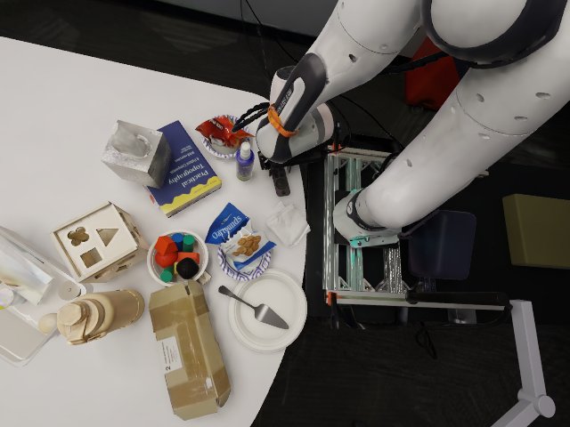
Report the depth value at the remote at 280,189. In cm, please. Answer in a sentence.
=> The distance from the camera to the remote at 280,189 is 87.4 centimeters.
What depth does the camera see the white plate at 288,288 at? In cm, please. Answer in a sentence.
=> Measured from the camera, the white plate at 288,288 is 81.0 centimeters away.
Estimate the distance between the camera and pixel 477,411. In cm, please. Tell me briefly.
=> The camera depth at pixel 477,411 is 159.0 centimeters.
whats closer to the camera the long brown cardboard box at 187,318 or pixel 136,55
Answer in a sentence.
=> Comparing how far the long brown cardboard box at 187,318 and pixel 136,55 are from the camera, the nearer is the long brown cardboard box at 187,318.
